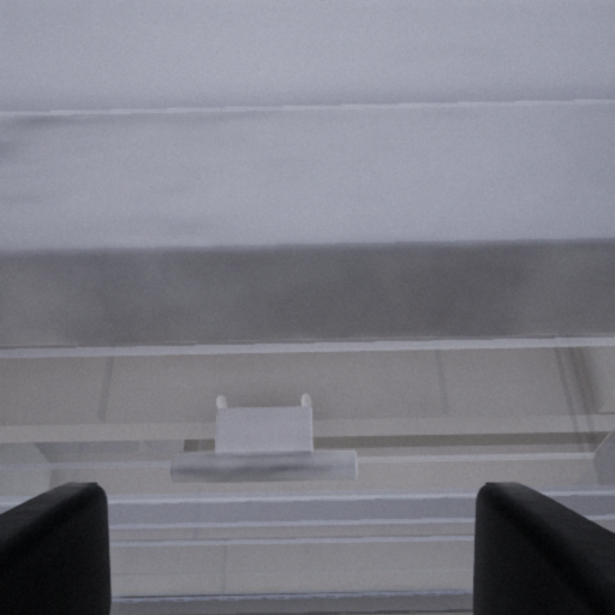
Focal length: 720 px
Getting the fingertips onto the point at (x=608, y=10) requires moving 4.2 cm right, 7.3 cm up and 0.5 cm forward.
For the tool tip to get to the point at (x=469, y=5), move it 2.4 cm right, 7.4 cm up and 0.6 cm forward.
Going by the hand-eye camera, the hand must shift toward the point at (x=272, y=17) up.
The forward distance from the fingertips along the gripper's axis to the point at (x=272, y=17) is 0.5 cm.
